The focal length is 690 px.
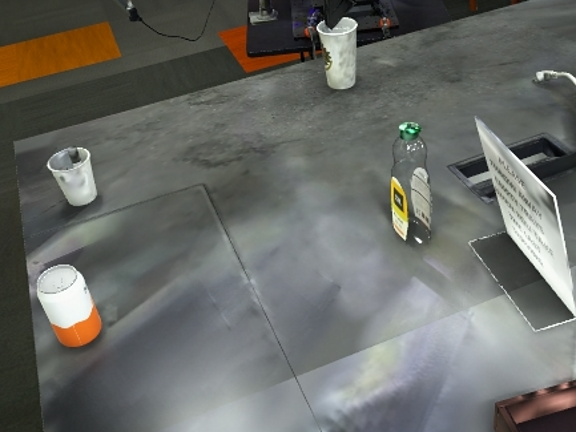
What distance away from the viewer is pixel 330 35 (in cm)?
150.4

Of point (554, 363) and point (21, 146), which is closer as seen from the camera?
point (554, 363)

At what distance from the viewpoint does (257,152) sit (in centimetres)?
144.4

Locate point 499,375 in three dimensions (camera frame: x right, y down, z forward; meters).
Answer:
(0.289, 0.217, 0.951)

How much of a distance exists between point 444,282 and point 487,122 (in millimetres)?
475

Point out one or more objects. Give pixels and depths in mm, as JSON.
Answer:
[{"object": "soda can", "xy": [76, 321], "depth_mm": 1049}, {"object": "clear plastic bottle", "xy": [407, 186], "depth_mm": 1086}, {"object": "white sign", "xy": [532, 283], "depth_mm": 1065}]

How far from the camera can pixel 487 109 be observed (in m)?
1.464

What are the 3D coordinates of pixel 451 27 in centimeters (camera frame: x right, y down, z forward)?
(43.1, -49.7, 178.9)

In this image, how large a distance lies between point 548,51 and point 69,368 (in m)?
1.273

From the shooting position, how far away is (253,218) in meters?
1.276

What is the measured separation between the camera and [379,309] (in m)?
1.070

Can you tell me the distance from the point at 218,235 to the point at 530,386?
0.582 m

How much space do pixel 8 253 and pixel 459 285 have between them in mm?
2251

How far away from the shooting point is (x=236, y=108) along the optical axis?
1595 millimetres

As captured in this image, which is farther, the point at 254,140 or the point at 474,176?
the point at 254,140

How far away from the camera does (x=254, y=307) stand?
3.624 ft

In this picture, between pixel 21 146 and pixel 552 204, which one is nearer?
pixel 552 204

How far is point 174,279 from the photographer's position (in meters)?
1.177
